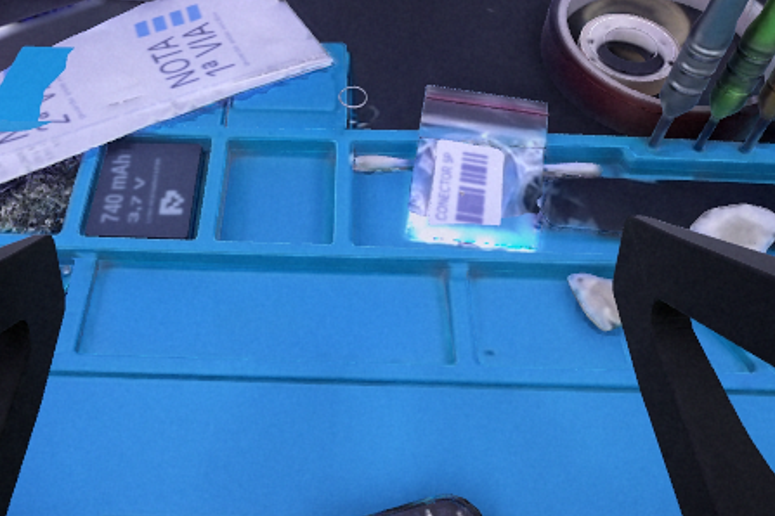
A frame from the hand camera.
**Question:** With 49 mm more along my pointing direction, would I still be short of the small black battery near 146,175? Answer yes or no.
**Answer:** yes

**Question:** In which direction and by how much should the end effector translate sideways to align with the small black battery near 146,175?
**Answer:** 6.1 cm left, more or less.

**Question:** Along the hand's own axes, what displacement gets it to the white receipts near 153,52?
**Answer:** Shift 6.7 cm left, 2.7 cm down and 17.4 cm forward.

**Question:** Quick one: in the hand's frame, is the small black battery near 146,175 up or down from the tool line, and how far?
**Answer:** The up/down offset of the small black battery near 146,175 from the tool axis, in the end effector's frame, is 4.9 cm down.

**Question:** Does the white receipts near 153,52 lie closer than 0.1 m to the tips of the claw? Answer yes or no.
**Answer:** no

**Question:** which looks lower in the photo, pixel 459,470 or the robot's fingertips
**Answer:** Pixel 459,470 is lower in the photo.

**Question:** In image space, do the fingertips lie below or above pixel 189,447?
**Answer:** The fingertips appear above pixel 189,447 in the image.

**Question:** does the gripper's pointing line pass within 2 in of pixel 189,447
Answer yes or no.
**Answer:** no

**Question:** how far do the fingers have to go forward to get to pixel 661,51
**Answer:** About 17.5 cm.

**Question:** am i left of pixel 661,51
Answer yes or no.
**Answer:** yes

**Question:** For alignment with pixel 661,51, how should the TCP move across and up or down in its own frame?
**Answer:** To line the gripper up with pixel 661,51 in its own frame, it should move 12.2 cm right and 2.6 cm down.

